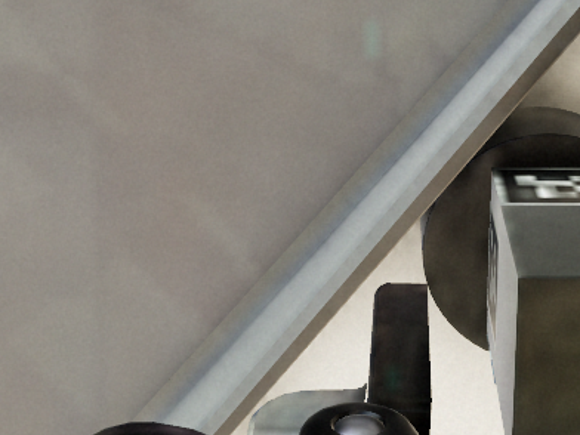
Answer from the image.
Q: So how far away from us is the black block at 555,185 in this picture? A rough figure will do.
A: It's about 20 cm away.
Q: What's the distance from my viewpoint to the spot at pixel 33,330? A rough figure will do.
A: Looks like 24 cm.
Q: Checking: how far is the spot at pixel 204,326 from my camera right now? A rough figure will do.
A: Maybe 24 cm.
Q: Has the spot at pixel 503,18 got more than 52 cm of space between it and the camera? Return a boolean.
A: false
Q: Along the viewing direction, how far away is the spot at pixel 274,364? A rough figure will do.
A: Its depth is about 22 cm.
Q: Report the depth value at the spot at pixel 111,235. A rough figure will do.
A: Roughly 24 cm.
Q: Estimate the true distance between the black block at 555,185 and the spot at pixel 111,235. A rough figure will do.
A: Best guess: 8 cm.
